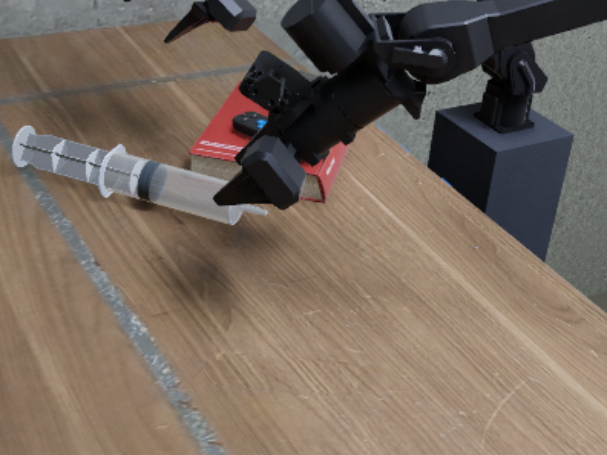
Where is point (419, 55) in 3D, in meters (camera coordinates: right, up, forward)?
(0.103, 0.152, 0.952)

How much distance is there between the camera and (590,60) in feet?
7.49

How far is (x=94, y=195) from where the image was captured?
4.128 feet

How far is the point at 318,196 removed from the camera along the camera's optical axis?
4.205 ft

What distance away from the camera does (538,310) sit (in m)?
1.12

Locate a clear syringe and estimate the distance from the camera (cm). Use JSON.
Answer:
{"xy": [86, 161], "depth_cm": 124.0}

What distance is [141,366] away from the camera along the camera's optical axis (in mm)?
992

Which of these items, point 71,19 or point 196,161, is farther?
point 71,19

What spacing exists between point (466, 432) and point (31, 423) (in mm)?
382

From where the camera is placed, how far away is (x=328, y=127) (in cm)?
101.1

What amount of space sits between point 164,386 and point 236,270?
20.8 centimetres

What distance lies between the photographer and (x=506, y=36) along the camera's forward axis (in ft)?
3.18

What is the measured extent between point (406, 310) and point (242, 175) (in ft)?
0.76

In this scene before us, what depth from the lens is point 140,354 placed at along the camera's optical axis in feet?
3.31

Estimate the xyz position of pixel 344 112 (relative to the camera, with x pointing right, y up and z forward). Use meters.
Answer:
(0.038, 0.107, 1.001)

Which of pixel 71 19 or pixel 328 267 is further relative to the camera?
pixel 71 19

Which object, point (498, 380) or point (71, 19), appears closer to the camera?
point (498, 380)

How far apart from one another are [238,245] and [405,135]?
1.02 m
